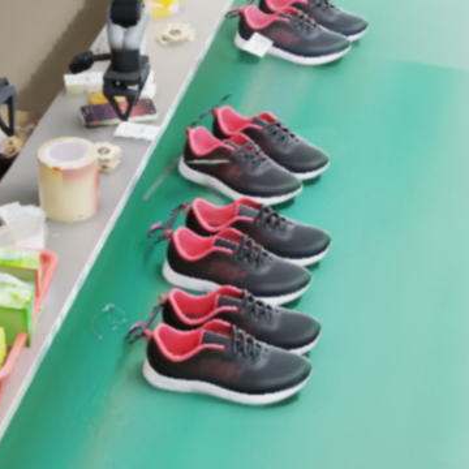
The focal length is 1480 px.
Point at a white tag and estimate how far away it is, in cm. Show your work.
Position in the image: (141, 132)
Opposite edges: (118, 127), (157, 132)
Size in pixels = sqrt((157 - 118)^2 + (132 - 127)^2) = 39 px
Real size: about 7.9 cm
Distance from the camera = focal length * real size / size in pixels = 1480 * 7.9 / 39 = 299.8 cm
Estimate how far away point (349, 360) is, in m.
2.327
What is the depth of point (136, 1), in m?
2.764
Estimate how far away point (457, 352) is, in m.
2.330
